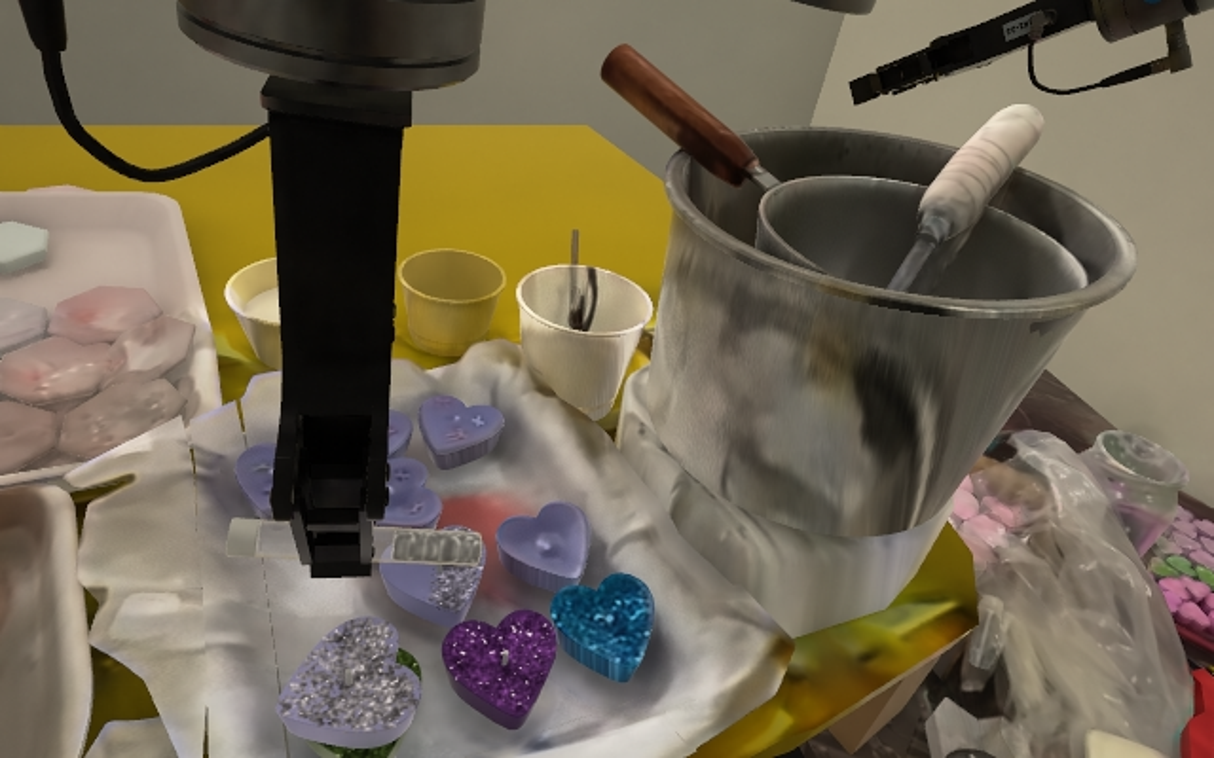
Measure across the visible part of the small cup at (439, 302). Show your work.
True span ≈ 4.7 cm
Edge pixels: (404, 302), (496, 302)
Span in pixels = 496 - 404 = 92 px
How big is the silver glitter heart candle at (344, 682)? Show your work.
True span ≈ 3.6 cm
Edge pixels: (312, 650), (399, 736)
Span in pixels = √((399 - 312)² + (736 - 650)²) = 122 px
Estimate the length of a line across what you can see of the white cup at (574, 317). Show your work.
True span ≈ 6.7 cm
Edge pixels: (530, 273), (626, 369)
Span in pixels = √((626 - 530)² + (369 - 273)²) = 136 px
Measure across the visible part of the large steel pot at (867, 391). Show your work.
True span ≈ 12.7 cm
Edge pixels: (654, 336), (1052, 358)
Span in pixels = √((1052 - 654)² + (358 - 336)²) = 399 px
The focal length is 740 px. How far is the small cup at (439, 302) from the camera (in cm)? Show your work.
Depth = focal length × true span / span in pixels = 740 × 4.7 / 92 = 37.8 cm
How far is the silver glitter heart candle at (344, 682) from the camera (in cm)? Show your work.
Depth = focal length × true span / span in pixels = 740 × 3.6 / 122 = 21.8 cm
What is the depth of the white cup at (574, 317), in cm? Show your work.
Depth = focal length × true span / span in pixels = 740 × 6.7 / 136 = 36.5 cm
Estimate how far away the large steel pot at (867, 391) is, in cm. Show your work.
Depth = focal length × true span / span in pixels = 740 × 12.7 / 399 = 23.6 cm
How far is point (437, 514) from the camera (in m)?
0.282
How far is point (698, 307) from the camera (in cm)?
24.3
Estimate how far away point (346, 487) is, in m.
0.186
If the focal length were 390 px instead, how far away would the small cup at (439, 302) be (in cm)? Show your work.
Depth = focal length × true span / span in pixels = 390 × 4.7 / 92 = 19.9 cm
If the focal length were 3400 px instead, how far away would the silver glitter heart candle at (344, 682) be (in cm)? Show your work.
Depth = focal length × true span / span in pixels = 3400 × 3.6 / 122 = 100.3 cm
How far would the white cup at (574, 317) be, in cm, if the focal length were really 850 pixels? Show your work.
Depth = focal length × true span / span in pixels = 850 × 6.7 / 136 = 41.9 cm
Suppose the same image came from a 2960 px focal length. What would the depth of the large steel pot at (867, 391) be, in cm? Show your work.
Depth = focal length × true span / span in pixels = 2960 × 12.7 / 399 = 94.2 cm
